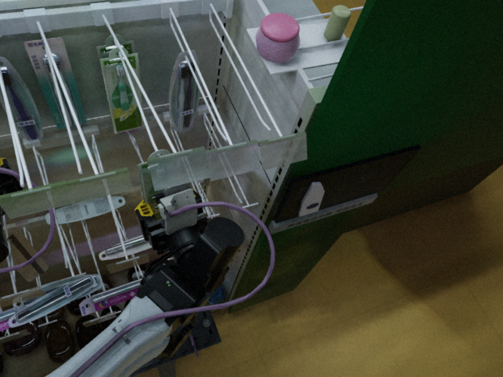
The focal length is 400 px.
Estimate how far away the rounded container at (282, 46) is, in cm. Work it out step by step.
True size ≈ 7.8 cm
Edge pixels: (278, 12), (278, 62)
Size in the image = 62 - 12 = 50 px
Distance from the camera = focal length · true size / size in the image = 400 · 7.8 / 50 = 62.4 cm
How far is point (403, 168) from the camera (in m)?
1.026
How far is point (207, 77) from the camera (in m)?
0.934
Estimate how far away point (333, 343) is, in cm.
188.7
